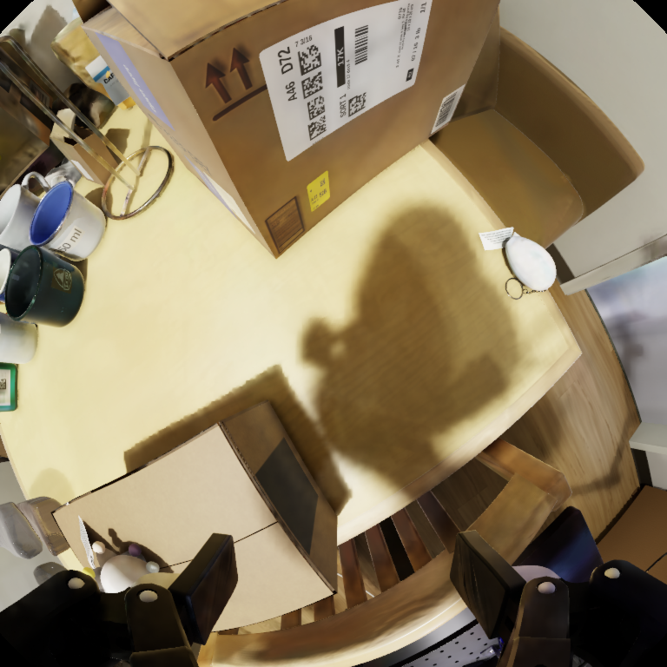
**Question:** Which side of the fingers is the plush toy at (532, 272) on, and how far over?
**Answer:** Right: 224 mm.

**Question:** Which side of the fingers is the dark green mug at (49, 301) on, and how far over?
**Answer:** Left: 367 mm.

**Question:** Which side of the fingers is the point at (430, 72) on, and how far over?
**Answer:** Right: 90 mm.

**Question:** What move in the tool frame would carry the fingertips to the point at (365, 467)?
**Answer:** Right: 30 mm, down: 37 mm and forward: 224 mm.

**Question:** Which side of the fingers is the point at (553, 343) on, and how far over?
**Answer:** Right: 277 mm.

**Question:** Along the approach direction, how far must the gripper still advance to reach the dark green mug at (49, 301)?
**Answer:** Approximately 165 mm.

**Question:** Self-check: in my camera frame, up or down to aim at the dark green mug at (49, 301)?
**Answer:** Up.

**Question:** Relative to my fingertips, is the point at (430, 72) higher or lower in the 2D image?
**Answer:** Higher.

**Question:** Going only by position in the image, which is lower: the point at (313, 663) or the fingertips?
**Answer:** The point at (313, 663).

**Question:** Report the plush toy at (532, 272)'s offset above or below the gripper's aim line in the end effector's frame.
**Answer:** Up: 175 mm.

